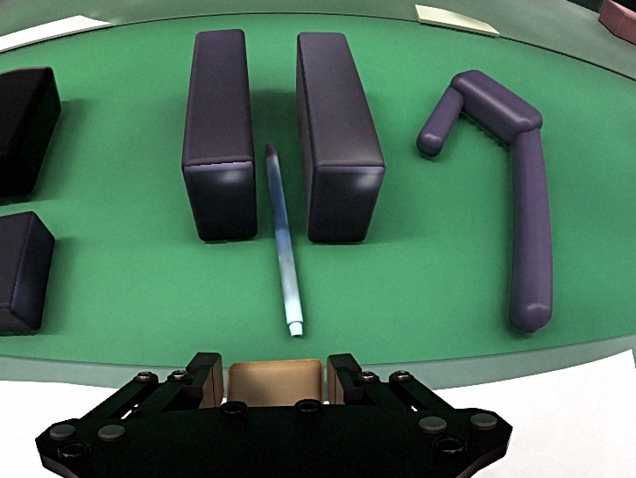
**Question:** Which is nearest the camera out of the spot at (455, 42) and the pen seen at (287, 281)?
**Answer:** The pen seen at (287, 281) is closer.

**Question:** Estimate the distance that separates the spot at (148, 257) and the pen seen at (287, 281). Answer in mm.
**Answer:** Straight line: 82 mm.

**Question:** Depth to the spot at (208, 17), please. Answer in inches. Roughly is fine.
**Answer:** About 15 in.

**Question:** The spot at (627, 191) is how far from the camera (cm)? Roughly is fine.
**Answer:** Close to 29 cm.

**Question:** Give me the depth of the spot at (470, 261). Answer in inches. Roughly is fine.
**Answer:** Roughly 9 in from the viewpoint.

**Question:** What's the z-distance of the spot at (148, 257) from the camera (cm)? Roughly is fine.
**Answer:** Maybe 21 cm.

